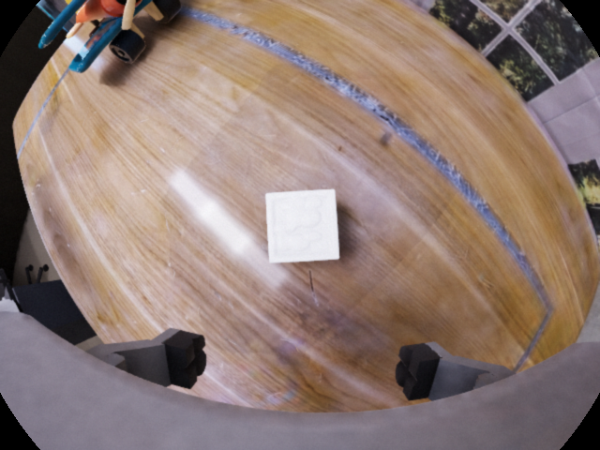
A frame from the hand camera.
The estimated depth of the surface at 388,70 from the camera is 24.2 cm.
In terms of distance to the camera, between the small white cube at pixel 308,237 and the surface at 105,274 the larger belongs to the surface at 105,274.
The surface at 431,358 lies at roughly 6.4 cm from the camera.
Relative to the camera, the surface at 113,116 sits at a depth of 24.4 cm.
